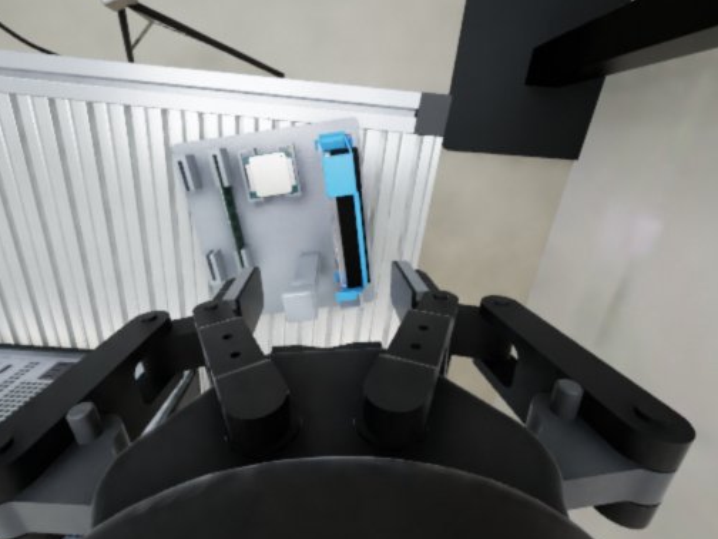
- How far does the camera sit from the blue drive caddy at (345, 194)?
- 22.0 centimetres.
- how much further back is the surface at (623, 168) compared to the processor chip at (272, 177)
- 67.3 centimetres.
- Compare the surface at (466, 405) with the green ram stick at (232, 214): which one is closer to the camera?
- The surface at (466, 405).
